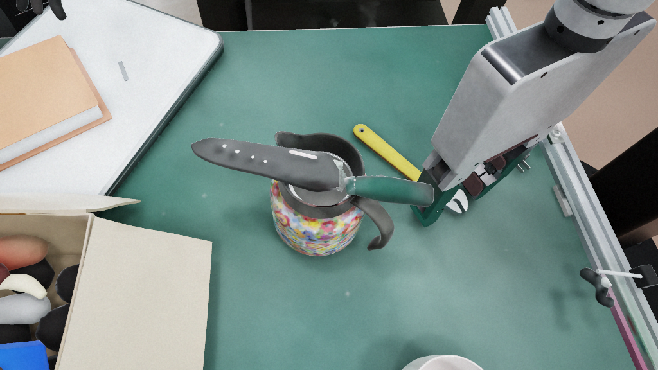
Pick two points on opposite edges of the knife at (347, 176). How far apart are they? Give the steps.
Actual size ~ 24.6 cm
Edge pixels: (194, 153), (433, 189)
Size in the image = sqrt((433 - 194)**2 + (189 - 153)**2) = 242 px
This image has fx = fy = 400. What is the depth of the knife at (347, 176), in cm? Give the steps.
Distance = focal length * actual size / size in the image = 400 * 24.6 / 242 = 40.7 cm
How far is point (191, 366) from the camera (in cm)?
38.9
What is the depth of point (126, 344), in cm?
35.9
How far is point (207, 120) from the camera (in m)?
0.59
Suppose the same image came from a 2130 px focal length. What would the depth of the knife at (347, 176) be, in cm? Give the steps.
Distance = focal length * actual size / size in the image = 2130 * 24.6 / 242 = 216.5 cm
